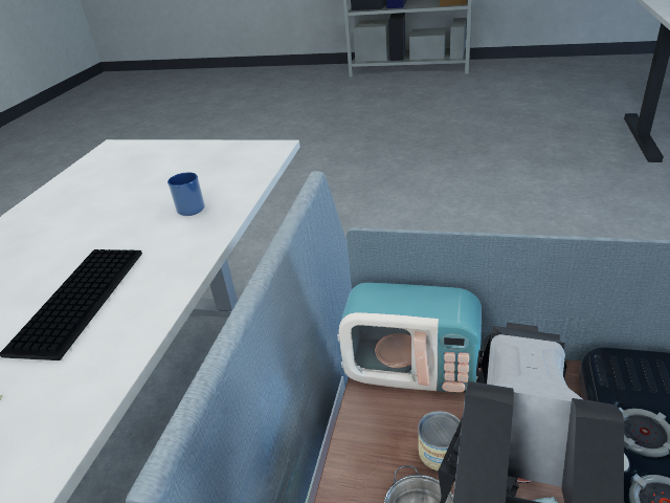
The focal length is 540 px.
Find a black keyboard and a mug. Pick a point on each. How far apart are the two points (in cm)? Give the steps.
Black keyboard: pixel (63, 330), depth ≈ 108.3 cm
Mug: pixel (182, 187), depth ≈ 140.5 cm
Gap across the image ≈ 35.9 cm
Depth gap = 140.5 - 108.3 = 32.2 cm
Total distance = √(gap across the image² + depth gap²) = √(35.9² + 32.2²) = 48.2 cm
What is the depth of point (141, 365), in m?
1.002
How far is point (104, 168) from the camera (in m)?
1.784
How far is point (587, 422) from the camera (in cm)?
31.3
